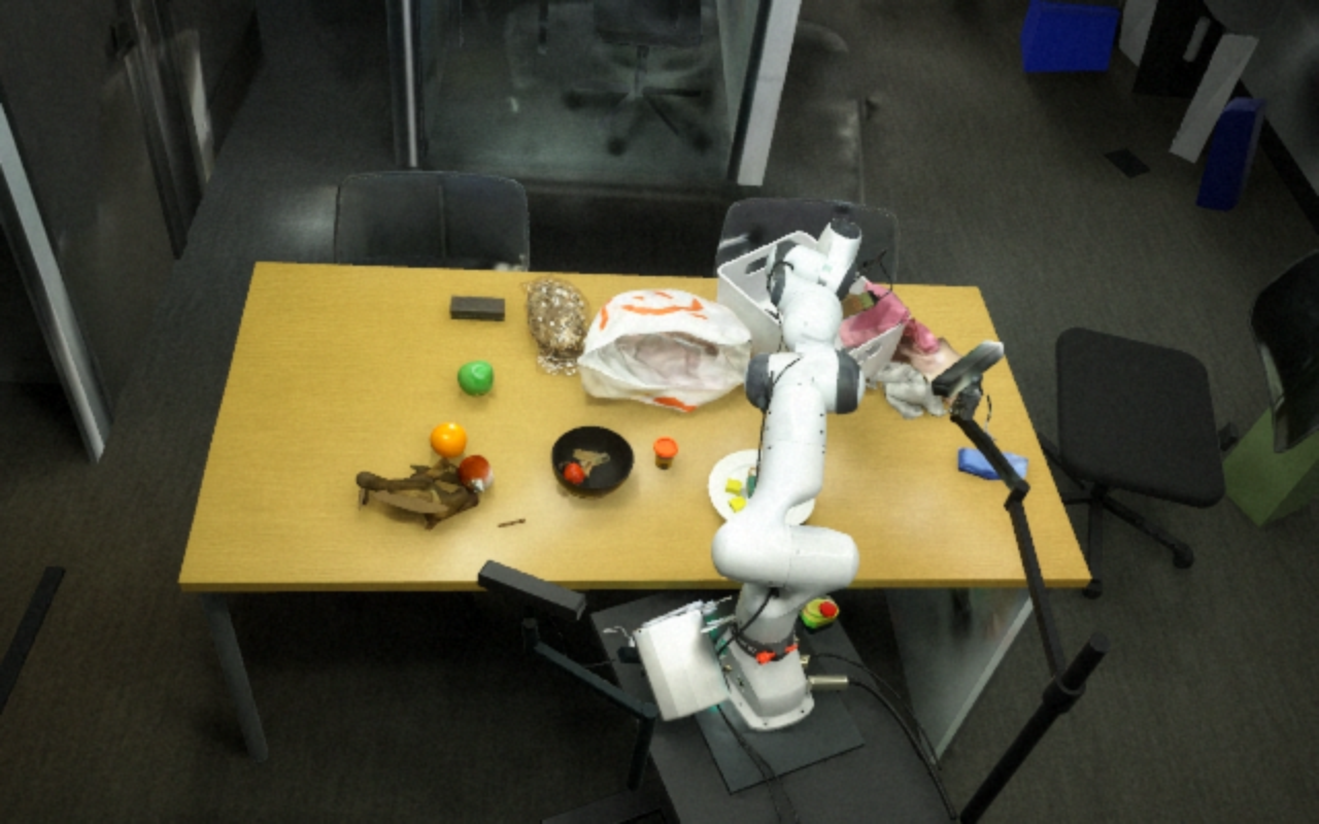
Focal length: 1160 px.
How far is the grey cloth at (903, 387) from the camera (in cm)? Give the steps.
True span ≈ 16.7 cm
Opposite edges: (882, 369), (935, 416)
Span in pixels = √((935 - 882)² + (416 - 369)²) = 71 px
Depth = focal length × true span / span in pixels = 1160 × 16.7 / 71 = 272.8 cm
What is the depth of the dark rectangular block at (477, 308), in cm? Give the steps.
True span ≈ 12.7 cm
Opposite edges: (449, 307), (504, 310)
Span in pixels = √((504 - 449)² + (310 - 307)²) = 55 px
Depth = focal length × true span / span in pixels = 1160 × 12.7 / 55 = 267.9 cm
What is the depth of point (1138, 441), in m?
3.19
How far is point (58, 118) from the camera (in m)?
3.02
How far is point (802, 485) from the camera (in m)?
1.98
